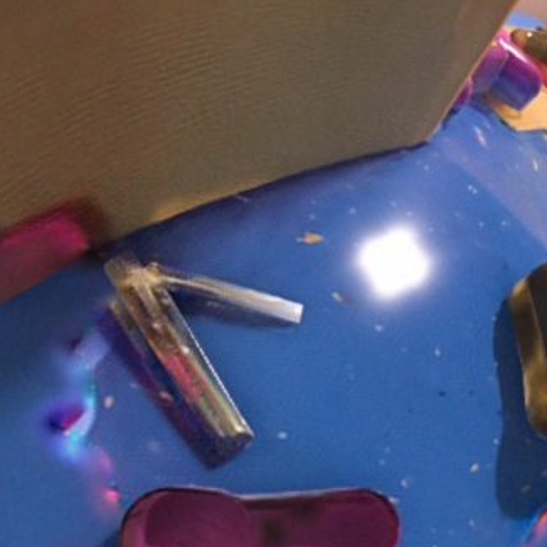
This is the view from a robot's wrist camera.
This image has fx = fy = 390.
Q: Say the depth of pixel [84, 143].
A: 99 mm
Q: Is pixel [160, 98] nearer to the point the photo was taken from than pixel [500, 58]?
A: yep
Q: need distance pixel [500, 58] to pixel [84, 143]
A: 256 mm
Q: Which of the two, pixel [529, 286] or pixel [246, 51], is further from the camera?
A: pixel [529, 286]
Q: Say how far pixel [199, 391] is from pixel [246, 51].
A: 105 mm
